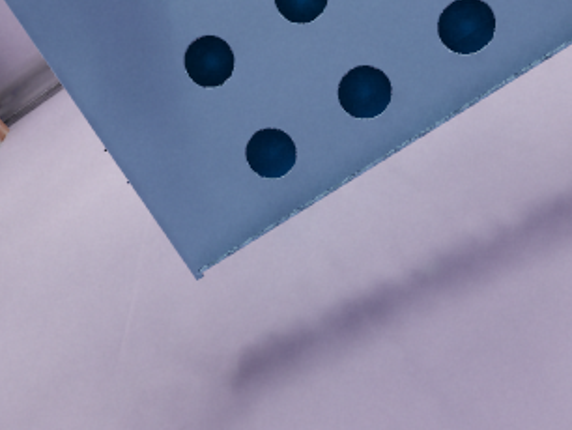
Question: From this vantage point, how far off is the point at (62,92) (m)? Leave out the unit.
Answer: 1.230

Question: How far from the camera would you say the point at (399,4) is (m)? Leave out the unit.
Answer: 0.297

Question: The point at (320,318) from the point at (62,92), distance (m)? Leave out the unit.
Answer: 0.961

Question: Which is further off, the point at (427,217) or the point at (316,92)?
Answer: point at (427,217)

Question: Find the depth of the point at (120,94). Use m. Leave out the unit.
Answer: 0.324

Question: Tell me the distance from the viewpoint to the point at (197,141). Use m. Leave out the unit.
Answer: 0.323

